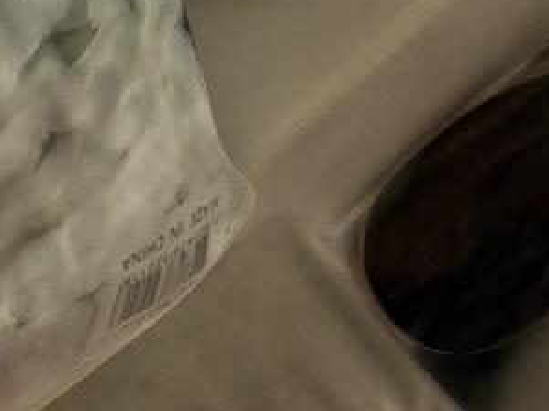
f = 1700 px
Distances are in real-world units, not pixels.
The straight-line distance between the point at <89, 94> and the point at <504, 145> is 12.3 in.
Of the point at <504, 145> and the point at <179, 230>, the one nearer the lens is the point at <179, 230>.
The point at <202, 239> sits 17.2 in from the camera.
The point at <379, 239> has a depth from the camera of 25.7 in.
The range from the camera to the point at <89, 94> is 14.6 in.
